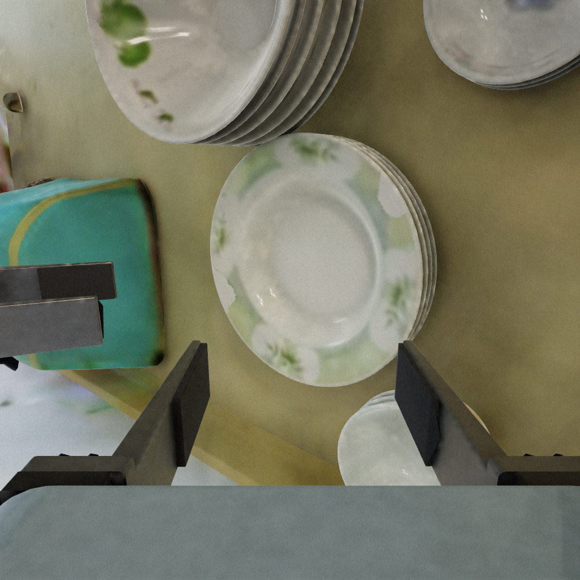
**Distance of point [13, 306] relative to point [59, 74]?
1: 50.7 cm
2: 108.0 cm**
1: 50.7 cm

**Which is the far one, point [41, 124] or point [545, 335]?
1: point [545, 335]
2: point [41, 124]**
2: point [41, 124]

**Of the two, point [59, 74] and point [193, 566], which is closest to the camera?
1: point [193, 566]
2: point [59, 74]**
1: point [193, 566]

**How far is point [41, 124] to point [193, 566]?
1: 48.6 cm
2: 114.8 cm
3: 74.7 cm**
3: 74.7 cm

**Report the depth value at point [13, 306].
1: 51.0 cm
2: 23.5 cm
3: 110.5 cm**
2: 23.5 cm

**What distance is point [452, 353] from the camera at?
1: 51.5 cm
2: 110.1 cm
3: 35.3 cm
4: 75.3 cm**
3: 35.3 cm

